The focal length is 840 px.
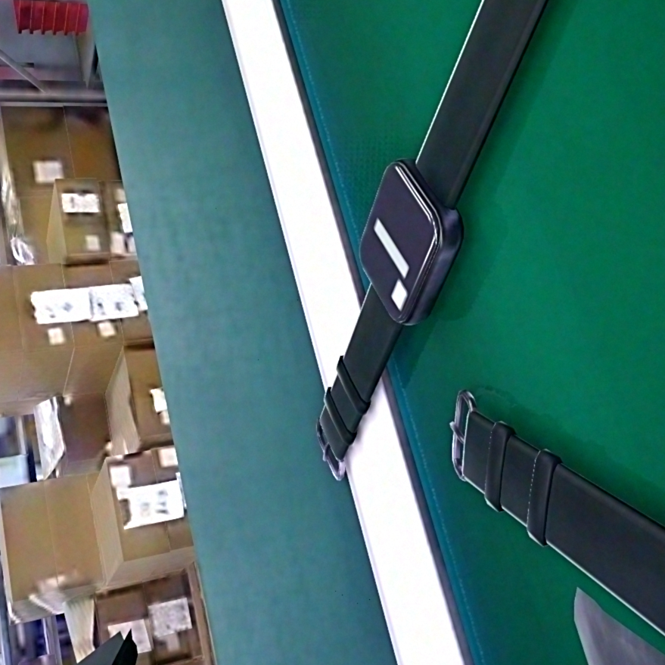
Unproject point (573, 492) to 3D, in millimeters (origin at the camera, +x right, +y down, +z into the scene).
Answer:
(55, 36, 191)

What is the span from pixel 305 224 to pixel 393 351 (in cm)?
7.2

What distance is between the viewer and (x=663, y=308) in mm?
172

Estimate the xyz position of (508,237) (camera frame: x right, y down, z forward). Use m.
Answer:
(0.045, -0.025, 0.215)

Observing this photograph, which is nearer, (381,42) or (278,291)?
(381,42)

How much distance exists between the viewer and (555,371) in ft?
0.670

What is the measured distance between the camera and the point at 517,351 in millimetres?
217

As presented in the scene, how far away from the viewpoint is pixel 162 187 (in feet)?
1.687

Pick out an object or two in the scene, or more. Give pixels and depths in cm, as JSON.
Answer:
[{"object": "black watch", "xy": [410, 224], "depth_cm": 23.4}]

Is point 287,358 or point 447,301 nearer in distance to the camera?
point 447,301

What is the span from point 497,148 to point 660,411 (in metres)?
0.080

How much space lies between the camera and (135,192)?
58.1cm

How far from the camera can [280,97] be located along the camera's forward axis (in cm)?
32.9

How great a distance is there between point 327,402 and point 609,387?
13.3cm

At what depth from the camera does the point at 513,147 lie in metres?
0.210

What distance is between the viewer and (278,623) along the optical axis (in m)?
0.399

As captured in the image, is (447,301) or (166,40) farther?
(166,40)

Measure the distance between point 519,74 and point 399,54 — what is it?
59 mm
